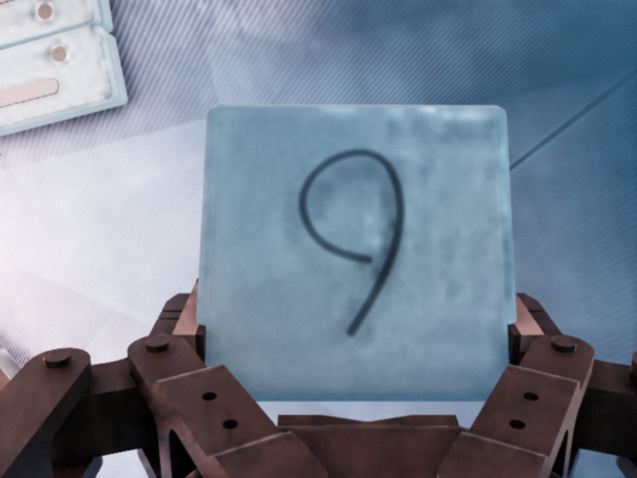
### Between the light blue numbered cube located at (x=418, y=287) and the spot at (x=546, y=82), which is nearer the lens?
light blue numbered cube located at (x=418, y=287)

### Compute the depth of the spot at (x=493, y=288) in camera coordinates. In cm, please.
15.4

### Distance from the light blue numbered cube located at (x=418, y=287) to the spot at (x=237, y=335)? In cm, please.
4.1

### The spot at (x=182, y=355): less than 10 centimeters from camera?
no

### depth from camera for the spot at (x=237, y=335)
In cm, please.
15.2

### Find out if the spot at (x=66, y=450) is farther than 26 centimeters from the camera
no

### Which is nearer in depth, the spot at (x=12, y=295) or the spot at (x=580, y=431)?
spot at (x=580, y=431)

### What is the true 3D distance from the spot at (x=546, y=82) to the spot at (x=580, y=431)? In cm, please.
15.5

